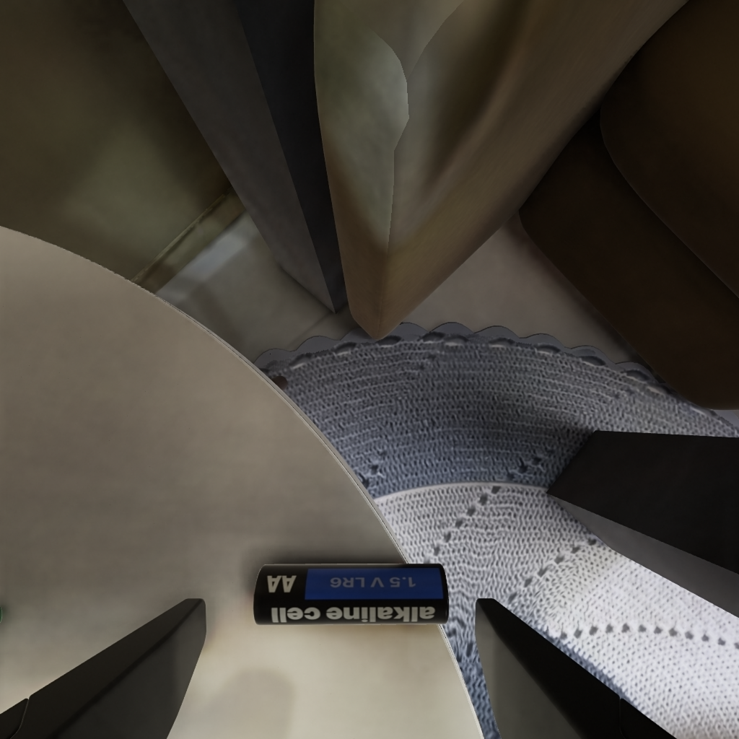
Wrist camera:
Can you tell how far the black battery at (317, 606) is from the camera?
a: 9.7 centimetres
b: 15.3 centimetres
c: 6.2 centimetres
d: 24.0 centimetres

a

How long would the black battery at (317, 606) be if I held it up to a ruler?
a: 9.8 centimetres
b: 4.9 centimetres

b

